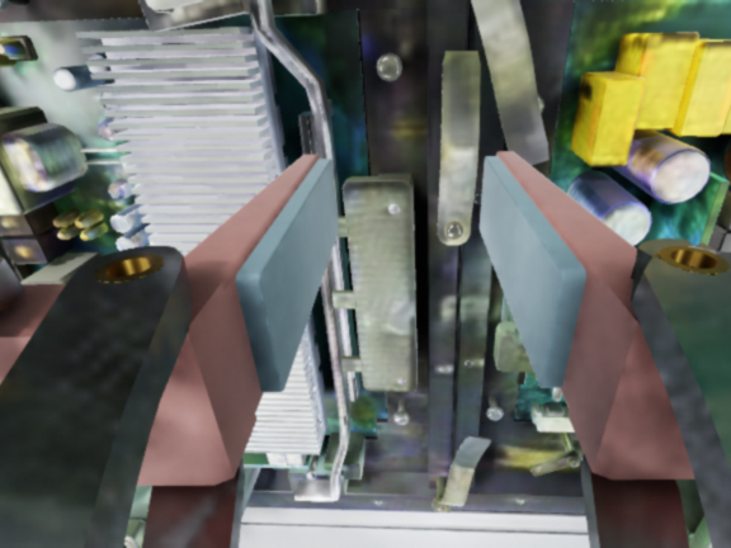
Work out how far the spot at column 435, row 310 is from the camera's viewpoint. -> About 0.190m
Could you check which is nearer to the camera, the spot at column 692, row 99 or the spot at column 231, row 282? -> The spot at column 231, row 282
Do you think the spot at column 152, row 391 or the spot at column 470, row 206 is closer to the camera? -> The spot at column 152, row 391
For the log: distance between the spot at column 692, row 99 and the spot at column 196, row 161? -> About 0.158m
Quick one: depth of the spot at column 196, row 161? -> About 0.141m
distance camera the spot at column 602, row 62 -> About 0.146m
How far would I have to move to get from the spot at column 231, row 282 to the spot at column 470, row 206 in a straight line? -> About 0.105m
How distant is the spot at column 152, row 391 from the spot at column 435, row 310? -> About 0.165m
